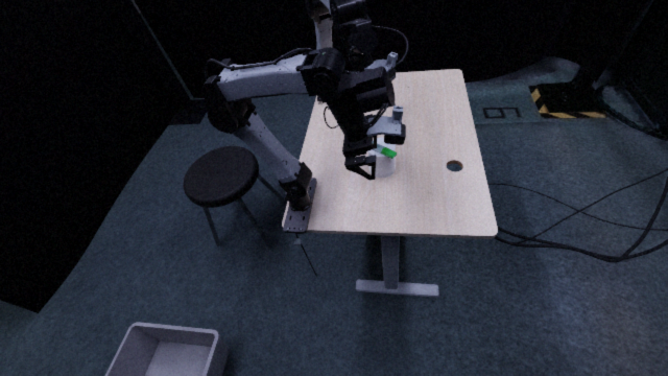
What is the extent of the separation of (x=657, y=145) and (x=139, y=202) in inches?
116.91

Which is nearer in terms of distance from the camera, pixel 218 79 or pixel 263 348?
pixel 218 79

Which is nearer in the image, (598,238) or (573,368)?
(573,368)

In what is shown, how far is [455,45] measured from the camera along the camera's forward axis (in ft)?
6.57

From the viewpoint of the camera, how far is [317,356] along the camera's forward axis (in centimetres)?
123.1

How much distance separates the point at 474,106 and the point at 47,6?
2480 mm

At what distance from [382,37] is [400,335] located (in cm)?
182.0

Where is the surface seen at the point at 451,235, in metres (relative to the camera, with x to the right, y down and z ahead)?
(0.312, 0.126, 0.815)

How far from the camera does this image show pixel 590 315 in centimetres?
117.7

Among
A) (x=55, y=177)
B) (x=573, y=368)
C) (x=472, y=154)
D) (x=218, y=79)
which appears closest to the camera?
(x=218, y=79)

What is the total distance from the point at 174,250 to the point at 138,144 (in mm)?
959

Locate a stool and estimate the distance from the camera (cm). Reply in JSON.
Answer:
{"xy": [232, 165], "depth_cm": 137.9}

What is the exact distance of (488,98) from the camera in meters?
2.05

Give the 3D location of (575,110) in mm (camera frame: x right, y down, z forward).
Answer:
(1465, -472, 1859)

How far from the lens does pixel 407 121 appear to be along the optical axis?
1118 millimetres

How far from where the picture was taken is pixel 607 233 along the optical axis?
1.37 meters

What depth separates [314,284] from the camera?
1423 millimetres

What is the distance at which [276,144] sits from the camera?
0.75 m
